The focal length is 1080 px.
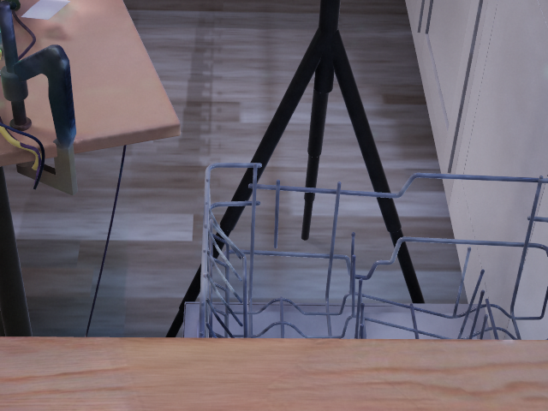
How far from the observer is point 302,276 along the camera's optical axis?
6.554ft

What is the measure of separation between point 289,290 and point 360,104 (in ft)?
1.897

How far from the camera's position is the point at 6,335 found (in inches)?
52.00

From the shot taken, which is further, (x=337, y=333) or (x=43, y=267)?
(x=43, y=267)

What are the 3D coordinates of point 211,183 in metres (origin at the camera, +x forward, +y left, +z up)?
(2.187, 0.127, 0.044)

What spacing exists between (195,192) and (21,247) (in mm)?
359

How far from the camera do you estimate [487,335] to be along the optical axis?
156.3cm

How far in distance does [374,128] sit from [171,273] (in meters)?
0.613

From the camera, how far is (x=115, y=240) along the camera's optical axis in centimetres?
205.3

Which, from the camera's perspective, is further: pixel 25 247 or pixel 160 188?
pixel 160 188

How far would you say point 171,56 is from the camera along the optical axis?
8.275 ft

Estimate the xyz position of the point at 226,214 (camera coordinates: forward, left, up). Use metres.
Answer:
(1.586, 0.070, -0.013)

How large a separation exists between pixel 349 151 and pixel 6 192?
1193mm

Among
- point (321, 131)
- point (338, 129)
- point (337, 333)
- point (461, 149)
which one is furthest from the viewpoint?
point (338, 129)

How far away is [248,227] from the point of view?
6.869ft

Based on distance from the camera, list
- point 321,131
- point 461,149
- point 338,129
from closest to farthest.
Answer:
1. point 321,131
2. point 461,149
3. point 338,129

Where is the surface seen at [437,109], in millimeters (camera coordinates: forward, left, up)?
(2178, -329, 194)

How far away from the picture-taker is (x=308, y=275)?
2002 millimetres

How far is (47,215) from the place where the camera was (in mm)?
2098

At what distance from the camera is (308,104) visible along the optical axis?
2403mm

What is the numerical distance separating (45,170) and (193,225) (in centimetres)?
103.0

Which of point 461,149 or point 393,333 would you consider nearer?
point 393,333

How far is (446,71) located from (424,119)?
25.5 centimetres
